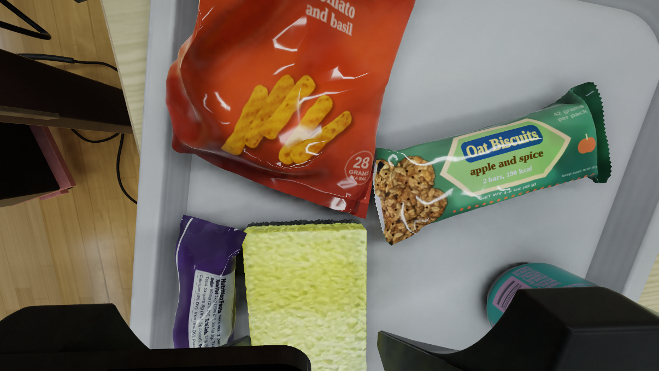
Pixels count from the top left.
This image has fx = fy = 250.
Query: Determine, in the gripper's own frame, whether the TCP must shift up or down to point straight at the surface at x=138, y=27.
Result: up
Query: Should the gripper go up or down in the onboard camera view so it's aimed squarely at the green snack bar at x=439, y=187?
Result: up
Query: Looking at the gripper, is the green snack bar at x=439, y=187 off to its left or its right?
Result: right
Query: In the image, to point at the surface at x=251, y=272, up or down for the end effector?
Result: up
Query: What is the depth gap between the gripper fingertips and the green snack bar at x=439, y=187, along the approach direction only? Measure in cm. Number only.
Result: 1.3
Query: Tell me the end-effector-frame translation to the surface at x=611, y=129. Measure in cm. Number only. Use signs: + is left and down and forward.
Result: [-18.1, -11.6, 4.2]
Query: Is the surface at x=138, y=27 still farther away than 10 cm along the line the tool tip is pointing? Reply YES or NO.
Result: NO.
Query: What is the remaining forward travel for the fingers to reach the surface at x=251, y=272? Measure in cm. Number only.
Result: 0.9
